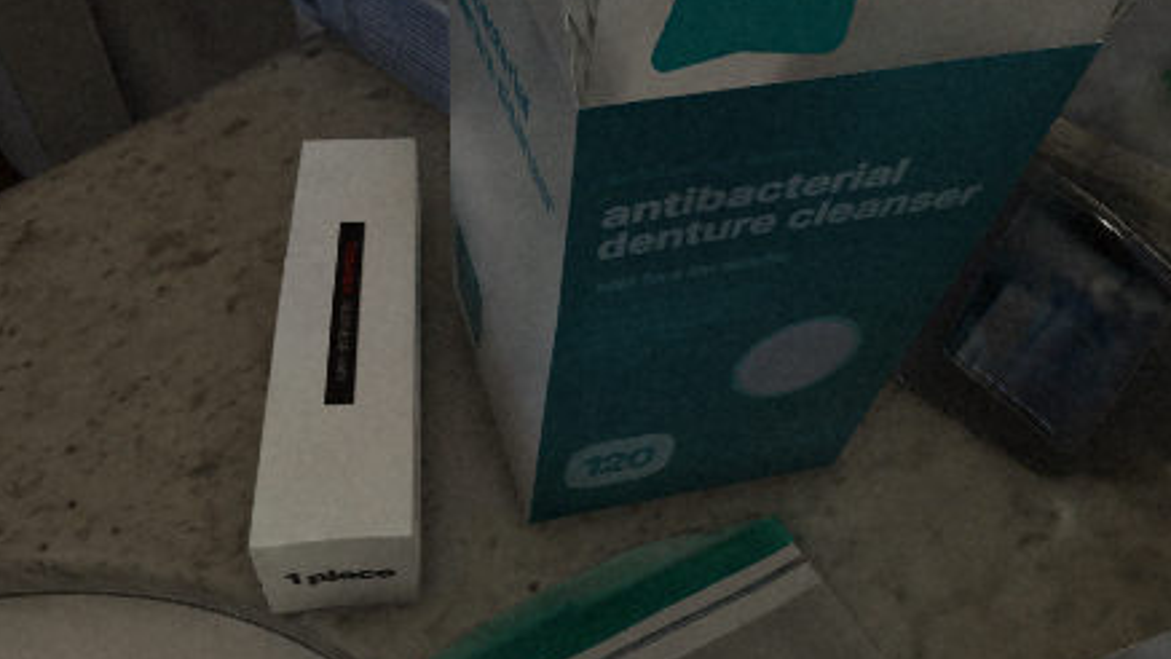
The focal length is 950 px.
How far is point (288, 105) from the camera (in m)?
0.41
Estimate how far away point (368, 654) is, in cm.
26.4
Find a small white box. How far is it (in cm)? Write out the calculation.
Pixel: (333, 478)
Endpoints: (271, 376), (420, 376)
Size in pixels = 420 − 271 = 149 px
Actual size ≈ 4.2 cm
Depth = focal length × actual size ÷ size in pixels = 950 × 4.2 ÷ 149 = 26.8 cm
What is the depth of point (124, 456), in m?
0.30
